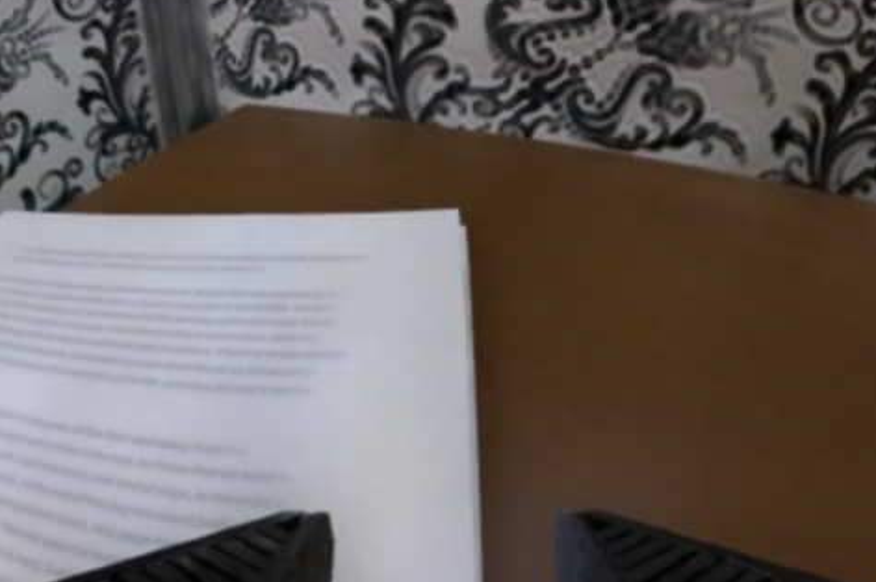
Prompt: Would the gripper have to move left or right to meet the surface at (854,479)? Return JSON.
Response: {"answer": "right"}

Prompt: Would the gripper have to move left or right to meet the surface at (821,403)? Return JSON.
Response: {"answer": "right"}

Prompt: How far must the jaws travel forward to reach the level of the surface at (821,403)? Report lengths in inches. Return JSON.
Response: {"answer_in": 2.2}

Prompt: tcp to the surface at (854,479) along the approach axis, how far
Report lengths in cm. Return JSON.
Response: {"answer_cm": 3.3}

